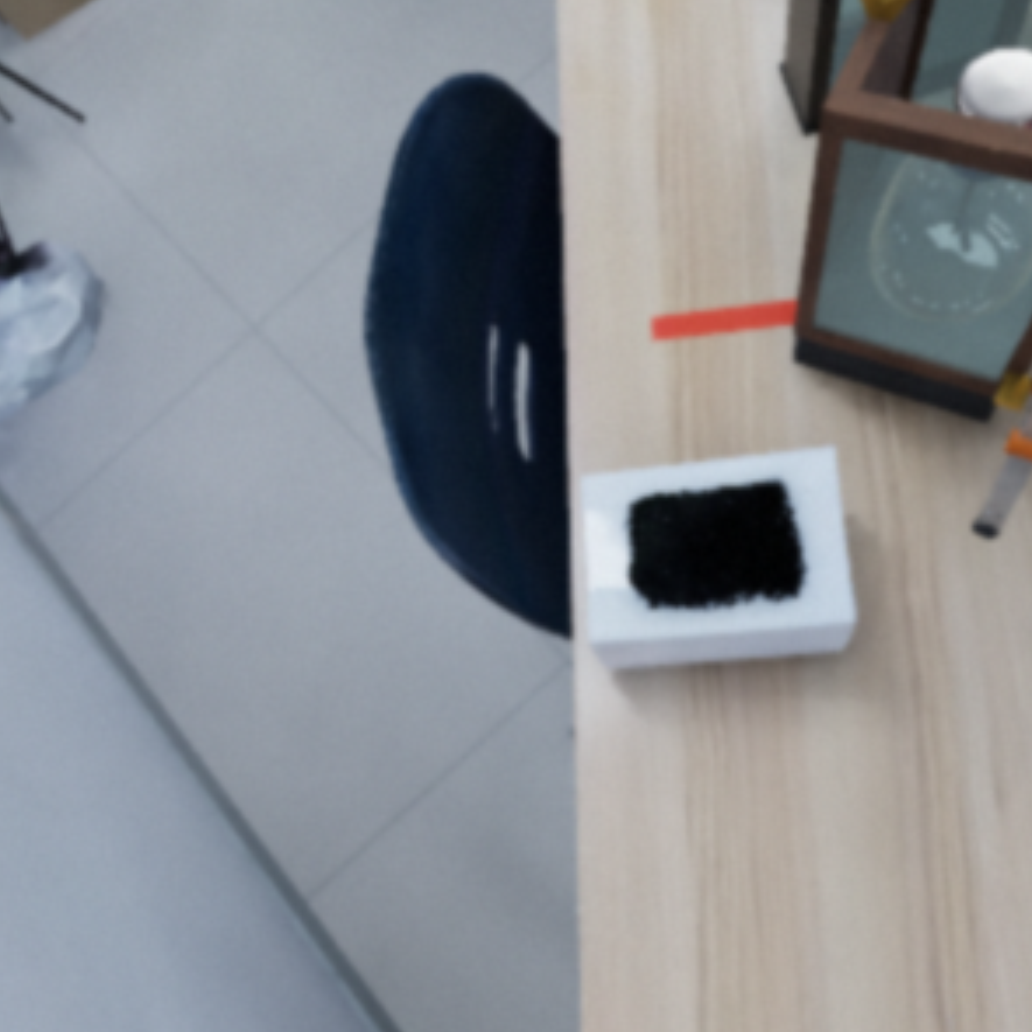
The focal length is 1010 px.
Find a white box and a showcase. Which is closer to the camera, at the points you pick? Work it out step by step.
White box: pixel (823, 596), depth ≈ 59.3 cm
Showcase: pixel (904, 236), depth ≈ 53.8 cm
Comparison: 53.8 < 59.3
Answer: showcase
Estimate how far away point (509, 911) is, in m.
1.376
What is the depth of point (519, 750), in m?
1.426
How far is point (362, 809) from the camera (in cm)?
146.1
